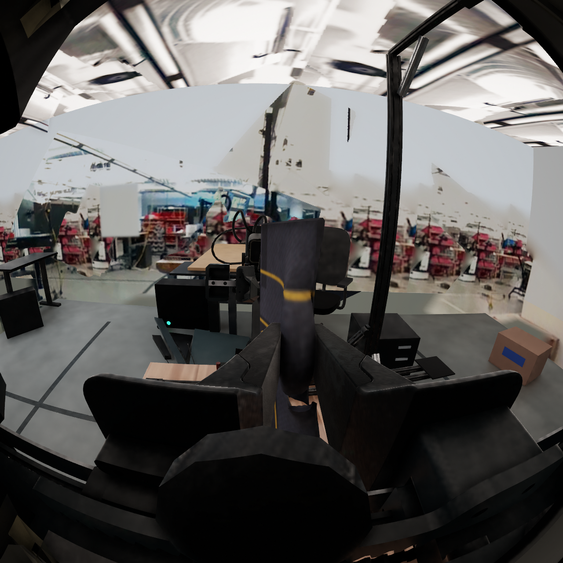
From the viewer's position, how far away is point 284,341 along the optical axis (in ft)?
0.31

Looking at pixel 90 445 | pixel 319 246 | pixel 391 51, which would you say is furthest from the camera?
pixel 90 445

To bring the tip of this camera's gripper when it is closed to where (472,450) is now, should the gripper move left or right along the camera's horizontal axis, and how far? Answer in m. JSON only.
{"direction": "right", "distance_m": 0.026}

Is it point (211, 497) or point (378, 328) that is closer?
point (211, 497)

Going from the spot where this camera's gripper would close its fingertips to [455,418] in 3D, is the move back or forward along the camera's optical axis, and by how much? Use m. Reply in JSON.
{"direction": "back", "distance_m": 0.073}

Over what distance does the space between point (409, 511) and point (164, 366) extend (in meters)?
1.06

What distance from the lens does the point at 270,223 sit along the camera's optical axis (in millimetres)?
160

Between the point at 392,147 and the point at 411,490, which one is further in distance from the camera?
the point at 392,147

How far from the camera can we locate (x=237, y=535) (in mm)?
18

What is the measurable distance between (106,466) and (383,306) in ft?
2.70

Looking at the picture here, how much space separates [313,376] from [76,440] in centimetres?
196.6

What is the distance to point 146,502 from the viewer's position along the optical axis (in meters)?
0.03

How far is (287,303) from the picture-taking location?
10.0cm

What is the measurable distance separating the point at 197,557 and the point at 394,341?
77.13 inches

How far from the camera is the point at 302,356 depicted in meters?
0.09

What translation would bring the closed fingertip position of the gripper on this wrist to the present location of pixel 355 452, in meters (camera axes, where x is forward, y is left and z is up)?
(-0.055, -0.012, -0.019)

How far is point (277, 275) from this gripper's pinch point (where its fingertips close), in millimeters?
43

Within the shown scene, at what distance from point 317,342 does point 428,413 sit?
5.7cm

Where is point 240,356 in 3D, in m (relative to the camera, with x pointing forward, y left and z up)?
(0.076, 0.012, -0.021)

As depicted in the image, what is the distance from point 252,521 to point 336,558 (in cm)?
1.1

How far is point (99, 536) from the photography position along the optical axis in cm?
2.6

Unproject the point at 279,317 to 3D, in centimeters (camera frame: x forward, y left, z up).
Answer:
(14.3, 0.1, -1.9)

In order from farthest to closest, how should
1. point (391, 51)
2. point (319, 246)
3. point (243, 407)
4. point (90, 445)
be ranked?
point (90, 445) → point (391, 51) → point (319, 246) → point (243, 407)

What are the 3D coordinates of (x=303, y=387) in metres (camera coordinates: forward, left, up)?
(0.099, -0.008, -0.040)

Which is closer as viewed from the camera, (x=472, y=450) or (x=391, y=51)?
(x=472, y=450)

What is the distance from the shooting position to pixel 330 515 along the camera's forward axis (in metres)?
0.02

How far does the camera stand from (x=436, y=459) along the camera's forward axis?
32 mm
